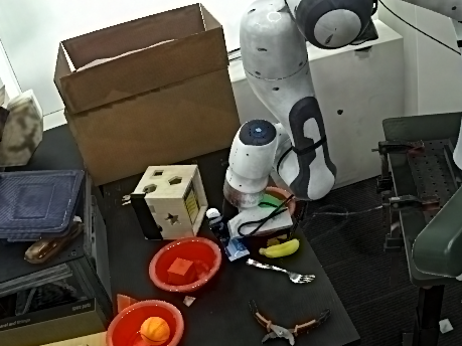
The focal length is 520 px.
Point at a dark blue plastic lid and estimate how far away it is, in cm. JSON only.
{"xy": [39, 208], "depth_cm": 136.0}
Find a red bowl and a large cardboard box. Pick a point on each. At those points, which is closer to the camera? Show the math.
Red bowl: pixel (196, 250), depth ≈ 127.4 cm
Large cardboard box: pixel (146, 91), depth ≈ 148.5 cm
Comparison: 127.4 < 148.5
Closer: red bowl
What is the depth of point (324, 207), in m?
2.45
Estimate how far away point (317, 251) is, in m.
2.23
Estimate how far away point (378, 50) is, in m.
2.08
